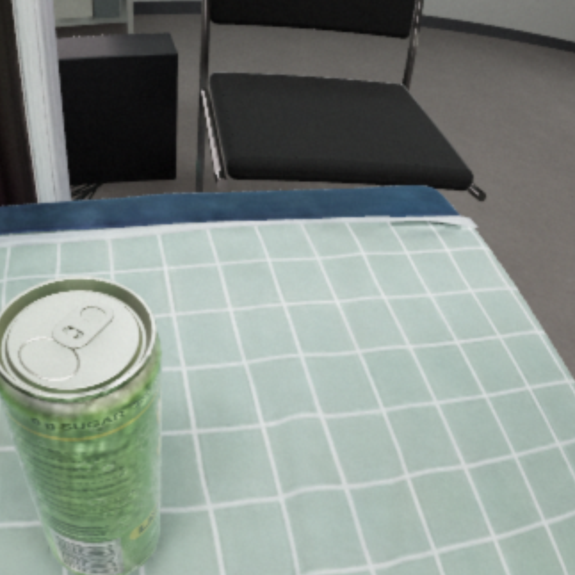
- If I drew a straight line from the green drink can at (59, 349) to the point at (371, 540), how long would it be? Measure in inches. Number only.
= 8.0
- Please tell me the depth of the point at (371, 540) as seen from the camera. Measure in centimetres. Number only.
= 29.8
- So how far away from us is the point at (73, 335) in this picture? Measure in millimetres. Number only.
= 179
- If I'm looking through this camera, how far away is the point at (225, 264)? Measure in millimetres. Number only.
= 443
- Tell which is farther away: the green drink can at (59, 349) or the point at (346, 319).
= point at (346, 319)
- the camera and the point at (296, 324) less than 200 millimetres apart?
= nope
